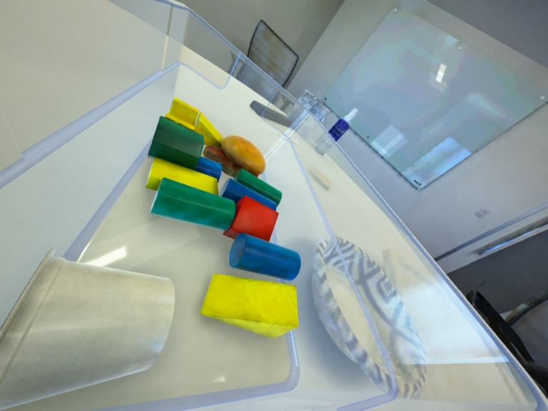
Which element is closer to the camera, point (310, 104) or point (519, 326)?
point (310, 104)

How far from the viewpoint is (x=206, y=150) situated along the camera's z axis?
23.0 centimetres

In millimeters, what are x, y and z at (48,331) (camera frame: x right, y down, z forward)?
(-65, 37, 54)

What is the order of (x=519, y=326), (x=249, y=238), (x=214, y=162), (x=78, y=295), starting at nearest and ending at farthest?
(x=78, y=295)
(x=249, y=238)
(x=214, y=162)
(x=519, y=326)

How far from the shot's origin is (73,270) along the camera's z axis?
0.221ft

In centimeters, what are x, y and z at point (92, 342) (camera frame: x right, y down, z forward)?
(-5.9, 4.5, 6.1)

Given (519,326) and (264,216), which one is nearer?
(264,216)

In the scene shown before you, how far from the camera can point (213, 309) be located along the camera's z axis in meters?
0.12

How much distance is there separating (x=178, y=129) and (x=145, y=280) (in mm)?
139

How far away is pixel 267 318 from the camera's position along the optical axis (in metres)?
0.12

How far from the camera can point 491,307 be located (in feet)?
2.09

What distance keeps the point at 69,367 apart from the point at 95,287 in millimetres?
23

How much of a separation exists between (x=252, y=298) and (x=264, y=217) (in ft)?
0.23

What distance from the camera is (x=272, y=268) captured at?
156 mm

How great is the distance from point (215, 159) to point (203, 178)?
0.06 meters

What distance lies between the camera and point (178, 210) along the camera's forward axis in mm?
138

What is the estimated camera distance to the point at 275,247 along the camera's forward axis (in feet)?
0.53
